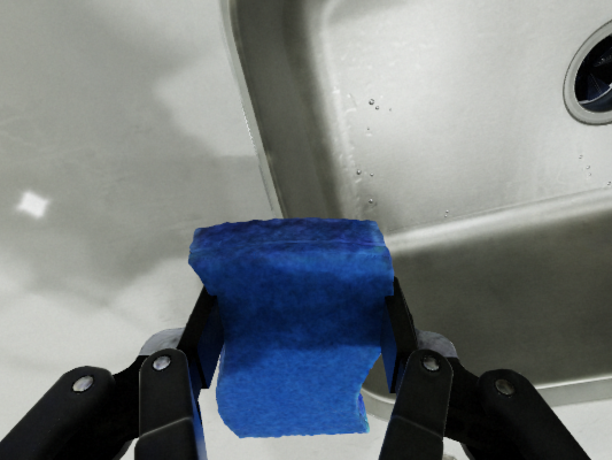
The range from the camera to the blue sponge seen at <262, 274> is 4.5 in.
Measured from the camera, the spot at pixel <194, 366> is 4.0 in away.
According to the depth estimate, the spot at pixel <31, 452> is 2.9 in from the camera.
